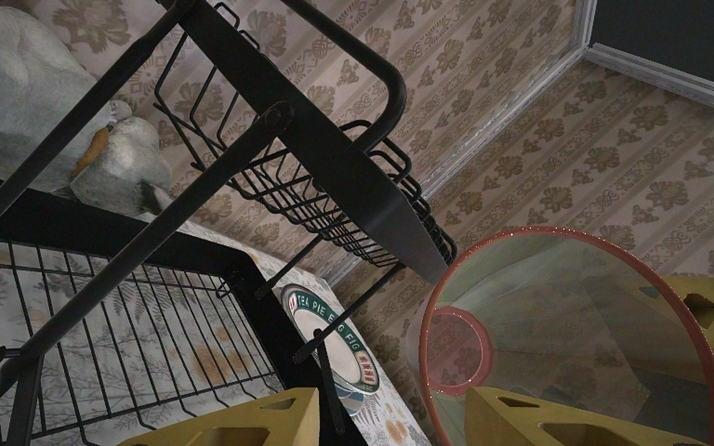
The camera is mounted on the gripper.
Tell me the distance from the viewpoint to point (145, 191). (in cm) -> 36.9 cm
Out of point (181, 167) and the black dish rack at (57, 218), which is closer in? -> the black dish rack at (57, 218)
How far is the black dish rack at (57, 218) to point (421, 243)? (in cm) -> 28.6 cm
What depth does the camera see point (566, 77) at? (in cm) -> 86.0 cm
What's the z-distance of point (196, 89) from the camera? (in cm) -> 45.7 cm
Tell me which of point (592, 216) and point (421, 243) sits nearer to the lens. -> point (421, 243)
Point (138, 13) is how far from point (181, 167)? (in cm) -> 21.1 cm
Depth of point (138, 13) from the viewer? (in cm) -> 37.4 cm
